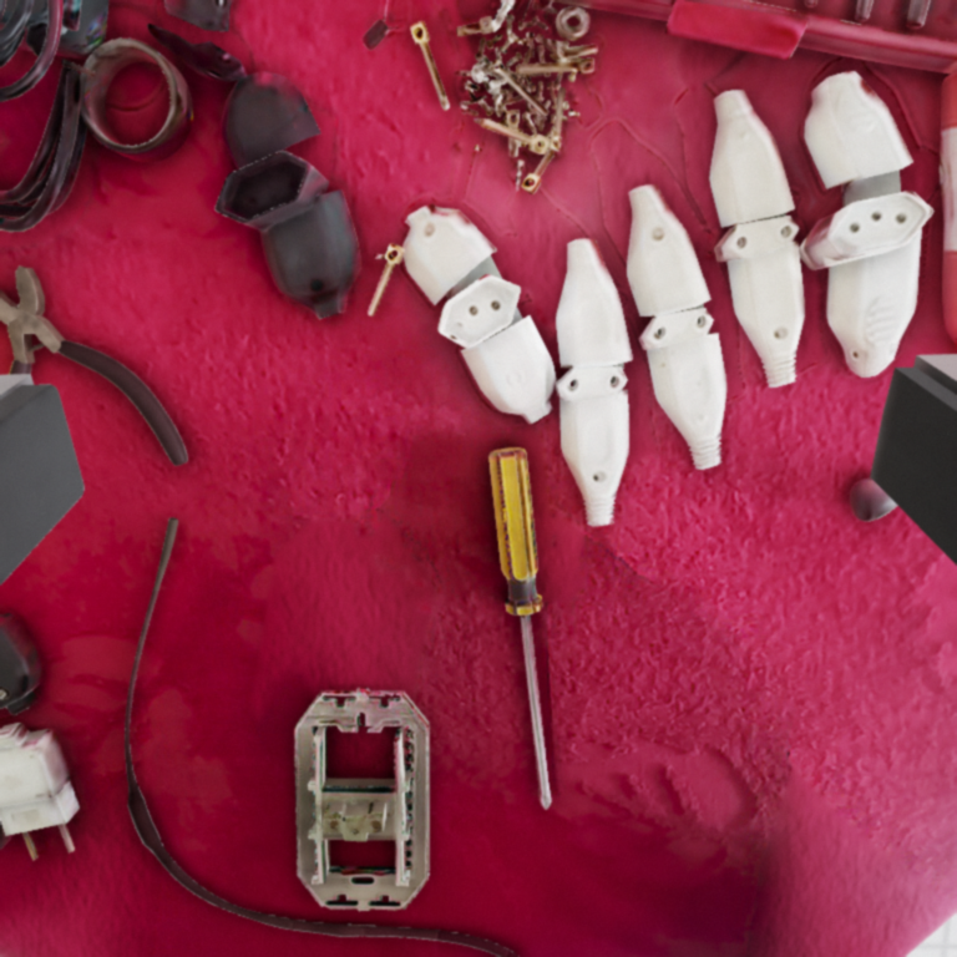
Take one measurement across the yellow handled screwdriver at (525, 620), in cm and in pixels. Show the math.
Actual size ≈ 17.8 cm
Endpoints: (507, 448), (545, 809)
Size in pixels = √((545 − 507)² + (809 − 448)²) = 363 px
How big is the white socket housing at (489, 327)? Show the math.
Actual size ≈ 10.5 cm
Endpoints: (417, 209), (544, 416)
Size in pixels = √((544 − 417)² + (416 − 209)²) = 243 px
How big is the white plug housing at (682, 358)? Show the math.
Actual size ≈ 12.7 cm
Endpoints: (645, 185), (707, 468)
Size in pixels = √((707 − 645)² + (468 − 185)²) = 290 px
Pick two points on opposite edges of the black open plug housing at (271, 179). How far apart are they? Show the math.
Actual size ≈ 10.3 cm
Endpoints: (235, 82), (322, 317)
Size in pixels = √((322 − 235)² + (317 − 82)²) = 251 px
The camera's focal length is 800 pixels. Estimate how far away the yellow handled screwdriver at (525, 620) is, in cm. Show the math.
Distance = focal length × actual size ÷ size in pixels = 800 × 17.8 ÷ 363 = 39.2 cm
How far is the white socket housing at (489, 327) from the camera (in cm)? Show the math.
Distance = focal length × actual size ÷ size in pixels = 800 × 10.5 ÷ 243 = 34.6 cm
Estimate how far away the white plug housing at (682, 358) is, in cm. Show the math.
Distance = focal length × actual size ÷ size in pixels = 800 × 12.7 ÷ 290 = 35.0 cm
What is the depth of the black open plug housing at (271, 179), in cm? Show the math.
Distance = focal length × actual size ÷ size in pixels = 800 × 10.3 ÷ 251 = 32.8 cm
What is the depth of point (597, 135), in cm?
34.8
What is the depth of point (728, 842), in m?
0.405
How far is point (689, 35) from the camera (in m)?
0.313
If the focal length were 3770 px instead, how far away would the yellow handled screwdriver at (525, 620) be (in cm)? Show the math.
Distance = focal length × actual size ÷ size in pixels = 3770 × 17.8 ÷ 363 = 184.9 cm
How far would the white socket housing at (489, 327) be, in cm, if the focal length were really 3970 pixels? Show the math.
Distance = focal length × actual size ÷ size in pixels = 3970 × 10.5 ÷ 243 = 171.5 cm
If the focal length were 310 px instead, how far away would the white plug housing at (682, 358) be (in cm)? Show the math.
Distance = focal length × actual size ÷ size in pixels = 310 × 12.7 ÷ 290 = 13.6 cm
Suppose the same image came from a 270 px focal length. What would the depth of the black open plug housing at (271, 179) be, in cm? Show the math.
Distance = focal length × actual size ÷ size in pixels = 270 × 10.3 ÷ 251 = 11.1 cm
